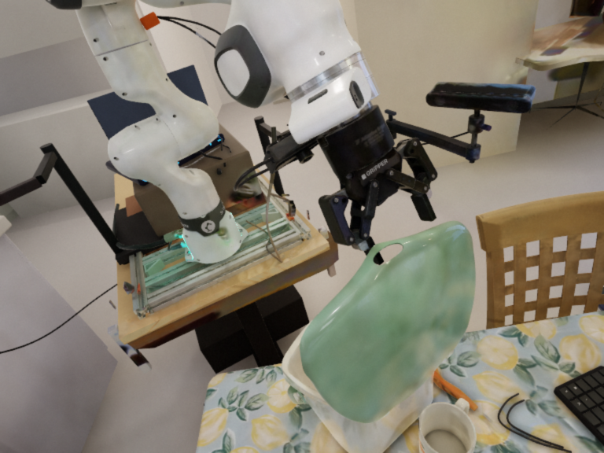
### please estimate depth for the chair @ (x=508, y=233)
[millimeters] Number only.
779

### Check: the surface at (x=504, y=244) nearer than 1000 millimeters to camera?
Yes.

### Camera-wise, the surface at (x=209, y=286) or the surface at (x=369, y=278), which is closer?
surface at (x=369, y=278)

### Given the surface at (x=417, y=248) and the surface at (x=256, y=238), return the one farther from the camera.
surface at (x=256, y=238)

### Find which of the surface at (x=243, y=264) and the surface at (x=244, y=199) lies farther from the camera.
surface at (x=244, y=199)

